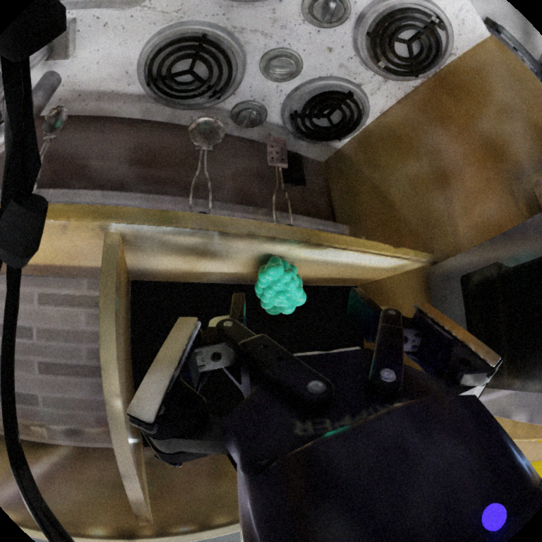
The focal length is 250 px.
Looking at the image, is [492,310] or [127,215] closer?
[127,215]

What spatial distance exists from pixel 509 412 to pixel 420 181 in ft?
0.910

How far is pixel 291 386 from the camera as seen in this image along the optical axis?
70mm

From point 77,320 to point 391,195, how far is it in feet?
1.311

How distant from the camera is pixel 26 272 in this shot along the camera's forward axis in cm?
15.3

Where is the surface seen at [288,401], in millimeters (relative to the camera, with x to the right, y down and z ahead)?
(6, 41, 71)

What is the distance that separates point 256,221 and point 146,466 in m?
0.211

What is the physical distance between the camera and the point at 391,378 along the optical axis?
6.9cm

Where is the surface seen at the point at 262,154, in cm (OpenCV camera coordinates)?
(-1.4, -18.8, 36.9)

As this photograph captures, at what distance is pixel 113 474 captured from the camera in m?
0.116

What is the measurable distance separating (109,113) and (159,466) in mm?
426

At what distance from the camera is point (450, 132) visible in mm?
213

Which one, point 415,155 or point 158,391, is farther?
point 415,155

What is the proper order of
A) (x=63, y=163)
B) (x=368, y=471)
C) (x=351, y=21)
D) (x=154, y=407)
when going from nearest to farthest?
(x=368, y=471) < (x=154, y=407) < (x=351, y=21) < (x=63, y=163)

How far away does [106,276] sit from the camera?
105 mm

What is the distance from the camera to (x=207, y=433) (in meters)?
0.063

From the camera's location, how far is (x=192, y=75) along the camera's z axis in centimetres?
22.1
